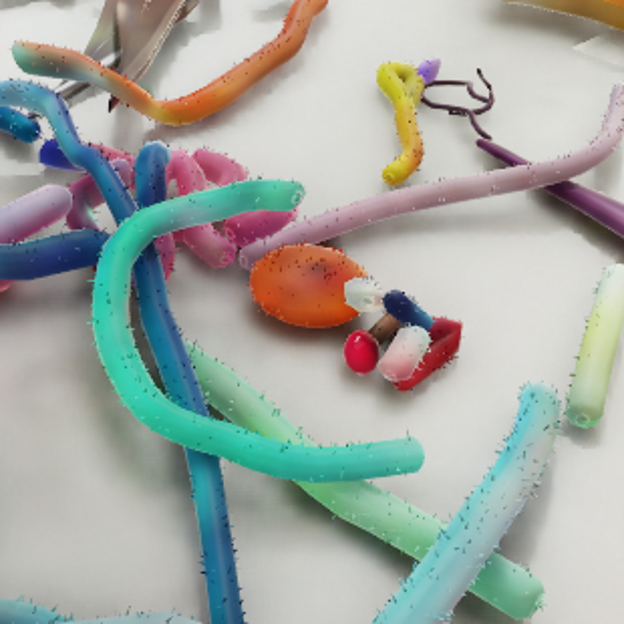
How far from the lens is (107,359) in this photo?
7.30 inches

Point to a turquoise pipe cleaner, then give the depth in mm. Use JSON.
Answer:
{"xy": [168, 419], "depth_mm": 176}

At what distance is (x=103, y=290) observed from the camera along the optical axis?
194mm

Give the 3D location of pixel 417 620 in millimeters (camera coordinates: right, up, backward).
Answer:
(12, -36, -143)

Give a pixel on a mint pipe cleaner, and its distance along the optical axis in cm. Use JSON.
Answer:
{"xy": [383, 510], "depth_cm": 17.3}

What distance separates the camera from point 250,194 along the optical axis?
0.211m

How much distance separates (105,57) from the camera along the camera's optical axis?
0.938 ft

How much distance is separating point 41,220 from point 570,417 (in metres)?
0.098

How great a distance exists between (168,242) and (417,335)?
0.170 feet

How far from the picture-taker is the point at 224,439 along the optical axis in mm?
174

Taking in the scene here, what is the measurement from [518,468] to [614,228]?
0.087m

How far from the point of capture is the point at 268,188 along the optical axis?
210mm

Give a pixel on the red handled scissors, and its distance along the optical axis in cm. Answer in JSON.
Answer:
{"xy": [139, 17], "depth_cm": 29.0}

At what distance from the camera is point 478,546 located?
6.07 inches

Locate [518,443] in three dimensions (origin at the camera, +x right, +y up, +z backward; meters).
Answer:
(0.030, -0.019, -0.178)

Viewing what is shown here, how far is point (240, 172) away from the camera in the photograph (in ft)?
0.794

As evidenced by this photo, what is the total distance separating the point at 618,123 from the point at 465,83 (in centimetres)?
3.8

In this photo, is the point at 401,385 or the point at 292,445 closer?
the point at 292,445
